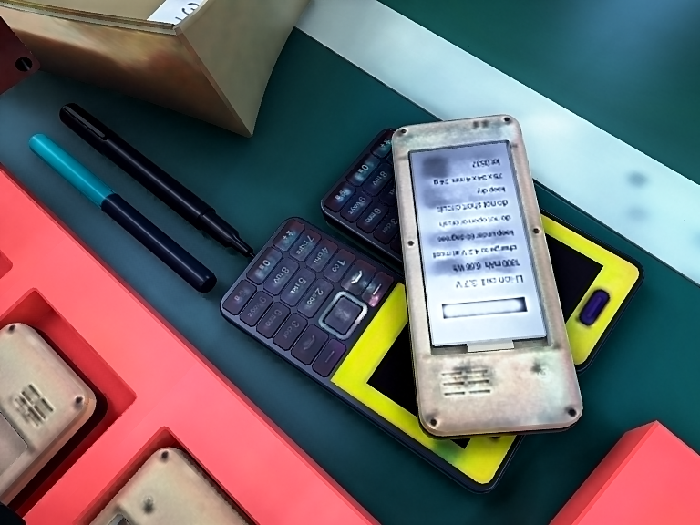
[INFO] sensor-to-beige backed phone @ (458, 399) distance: 6.5 inches.
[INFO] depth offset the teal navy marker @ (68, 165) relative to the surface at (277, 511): 3.4 inches.
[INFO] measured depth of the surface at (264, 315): 7.8 inches.
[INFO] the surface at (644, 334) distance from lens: 7.6 inches.
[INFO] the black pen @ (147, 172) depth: 9.3 inches.
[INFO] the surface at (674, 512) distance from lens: 5.7 inches.
